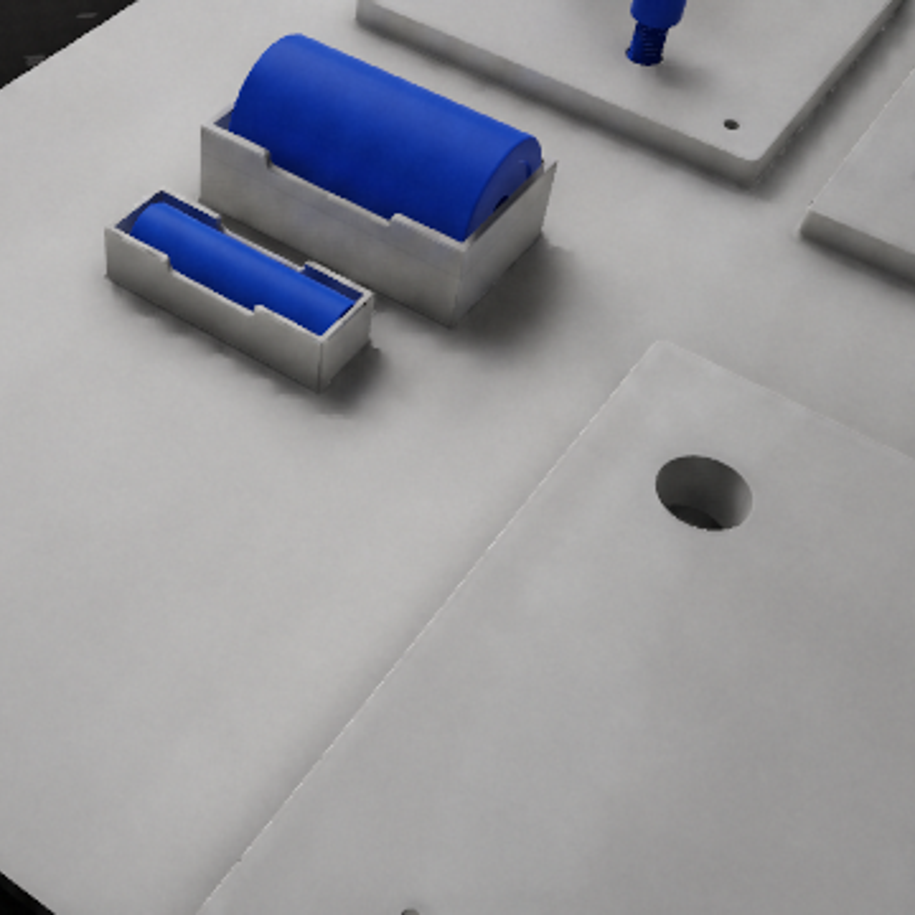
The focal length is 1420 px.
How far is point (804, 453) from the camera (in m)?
0.255
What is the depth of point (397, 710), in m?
0.215
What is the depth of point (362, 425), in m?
0.273
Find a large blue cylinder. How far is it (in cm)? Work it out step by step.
Position in the image: (433, 176)
Edges: (244, 82), (508, 198)
Apparent size = sqrt((508 - 244)^2 + (198 - 82)^2) = 288 px
True size ≈ 6.0 cm
Depth = focal length * true size / apparent size = 1420 * 6.0 / 288 = 29.6 cm
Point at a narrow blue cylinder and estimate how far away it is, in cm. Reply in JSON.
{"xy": [316, 313], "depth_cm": 27.3}
